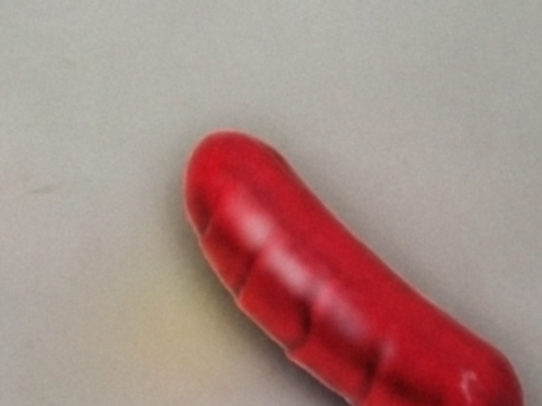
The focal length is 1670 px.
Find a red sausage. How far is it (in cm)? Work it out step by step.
Pixel: (259, 196)
Edge pixels: (292, 360), (382, 260)
Size in the image = sqrt((382 - 292)^2 + (360 - 260)^2) = 135 px
Real size ≈ 2.9 cm
Depth = focal length * real size / size in the image = 1670 * 2.9 / 135 = 35.9 cm
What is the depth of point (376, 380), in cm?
34.3
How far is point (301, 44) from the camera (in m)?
0.413
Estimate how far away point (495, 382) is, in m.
0.340
